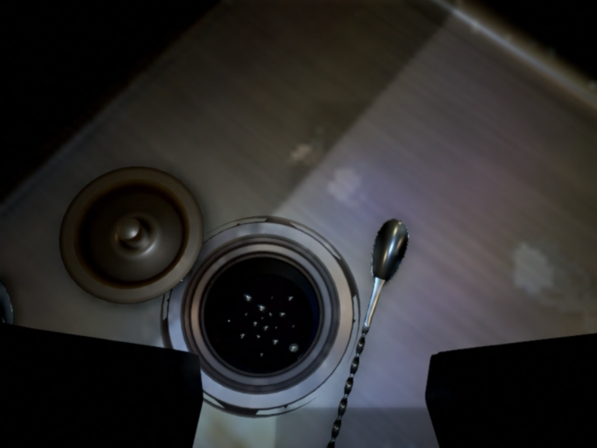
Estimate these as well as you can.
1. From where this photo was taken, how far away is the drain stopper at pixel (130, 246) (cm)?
Somewhere near 28.9 cm.
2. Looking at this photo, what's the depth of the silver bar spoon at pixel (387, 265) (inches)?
It's about 11.5 in away.
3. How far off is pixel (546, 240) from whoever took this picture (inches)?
Looks like 11.8 in.
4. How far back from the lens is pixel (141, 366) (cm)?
Estimated at 6.3 cm.
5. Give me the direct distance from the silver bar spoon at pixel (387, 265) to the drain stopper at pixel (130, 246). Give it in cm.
~15.1 cm
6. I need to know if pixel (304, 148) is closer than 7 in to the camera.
No
